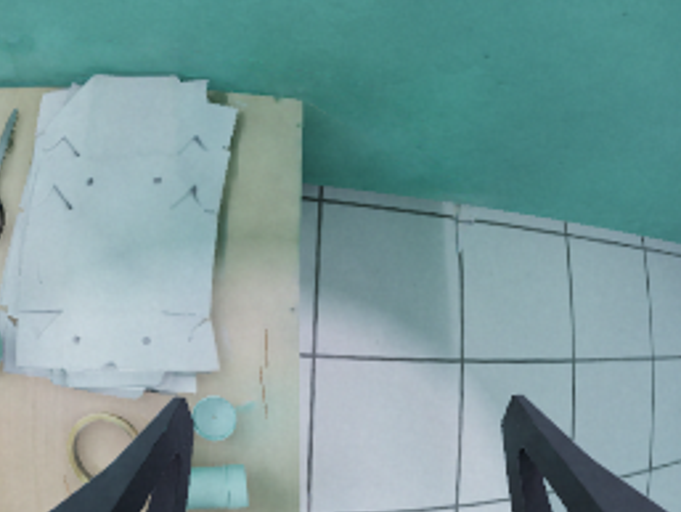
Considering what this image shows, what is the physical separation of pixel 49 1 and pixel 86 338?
37.2cm

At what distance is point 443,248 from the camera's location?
921 millimetres

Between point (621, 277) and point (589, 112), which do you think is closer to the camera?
point (589, 112)

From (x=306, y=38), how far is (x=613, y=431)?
3.415ft

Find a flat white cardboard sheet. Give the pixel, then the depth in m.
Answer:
(104, 271), 0.472 m

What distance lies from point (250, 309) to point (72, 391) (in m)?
0.229

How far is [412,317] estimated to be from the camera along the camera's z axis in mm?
870

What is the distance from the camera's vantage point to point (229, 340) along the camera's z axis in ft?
1.666

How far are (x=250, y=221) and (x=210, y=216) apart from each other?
48 millimetres

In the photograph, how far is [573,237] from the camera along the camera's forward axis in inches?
39.90

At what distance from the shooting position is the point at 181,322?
19.11 inches

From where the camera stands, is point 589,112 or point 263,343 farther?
point 589,112

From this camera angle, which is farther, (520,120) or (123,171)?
(520,120)

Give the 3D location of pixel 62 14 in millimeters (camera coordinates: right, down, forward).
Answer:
(-305, -269, 407)

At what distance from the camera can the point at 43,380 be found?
44.4cm

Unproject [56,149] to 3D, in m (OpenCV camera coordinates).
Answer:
(-0.351, -0.134, 0.498)

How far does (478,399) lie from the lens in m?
0.862

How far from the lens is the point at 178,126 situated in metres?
0.534
